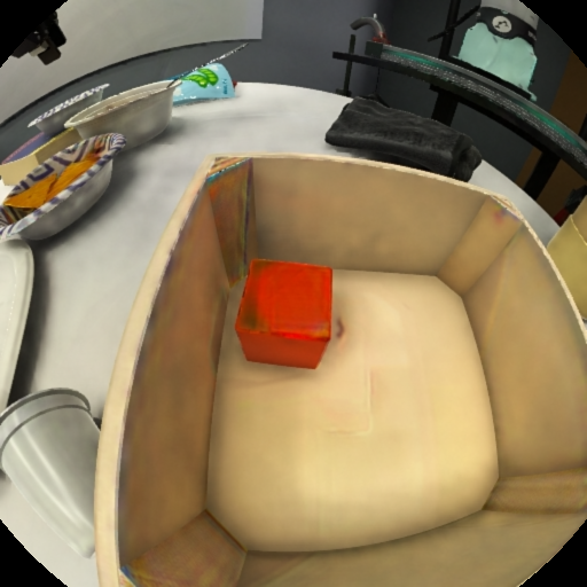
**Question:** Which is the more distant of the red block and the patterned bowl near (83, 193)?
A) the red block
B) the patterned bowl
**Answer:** B

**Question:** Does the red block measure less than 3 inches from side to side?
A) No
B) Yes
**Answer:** B

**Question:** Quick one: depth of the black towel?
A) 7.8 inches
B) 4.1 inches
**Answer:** A

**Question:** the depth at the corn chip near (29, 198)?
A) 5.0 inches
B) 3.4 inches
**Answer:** A

